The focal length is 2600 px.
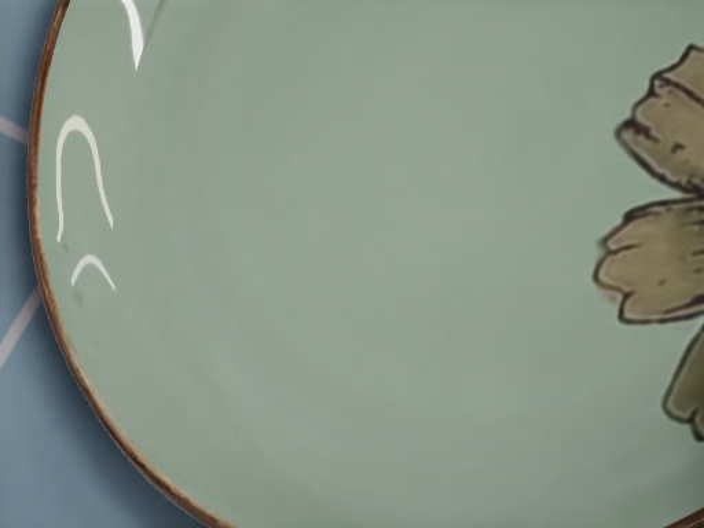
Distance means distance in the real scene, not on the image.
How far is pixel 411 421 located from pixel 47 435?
82mm

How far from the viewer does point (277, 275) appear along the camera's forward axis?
55.0cm

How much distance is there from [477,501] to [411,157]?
0.077 m

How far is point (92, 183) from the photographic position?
1.836 feet

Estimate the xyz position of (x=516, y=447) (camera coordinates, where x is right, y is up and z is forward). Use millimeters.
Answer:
(33, -37, 522)

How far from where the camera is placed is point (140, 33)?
0.569 meters

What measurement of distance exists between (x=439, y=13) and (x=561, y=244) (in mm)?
59

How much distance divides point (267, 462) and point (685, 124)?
11.0cm

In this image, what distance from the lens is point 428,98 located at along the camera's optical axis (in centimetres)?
55.1

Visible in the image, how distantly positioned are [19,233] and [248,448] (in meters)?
0.078

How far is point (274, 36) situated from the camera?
22.25 inches

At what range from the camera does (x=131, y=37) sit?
56.8 cm

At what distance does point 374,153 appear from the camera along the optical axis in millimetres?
551

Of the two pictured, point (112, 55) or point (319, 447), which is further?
point (112, 55)

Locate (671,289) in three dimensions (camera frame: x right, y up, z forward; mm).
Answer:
(64, -5, 522)

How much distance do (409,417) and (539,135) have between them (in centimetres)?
6.5

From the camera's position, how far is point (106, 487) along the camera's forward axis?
553 mm

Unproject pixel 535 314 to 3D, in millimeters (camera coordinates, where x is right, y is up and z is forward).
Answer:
(37, -10, 530)

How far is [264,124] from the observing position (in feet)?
1.839
